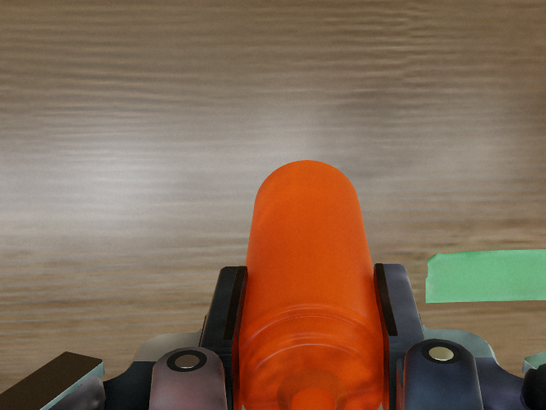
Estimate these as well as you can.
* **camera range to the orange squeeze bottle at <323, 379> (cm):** 12.3
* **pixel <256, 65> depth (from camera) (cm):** 23.5
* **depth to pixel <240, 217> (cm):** 25.5
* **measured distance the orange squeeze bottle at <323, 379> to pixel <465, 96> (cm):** 14.8
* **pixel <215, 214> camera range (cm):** 25.5
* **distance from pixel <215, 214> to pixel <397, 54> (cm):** 9.3
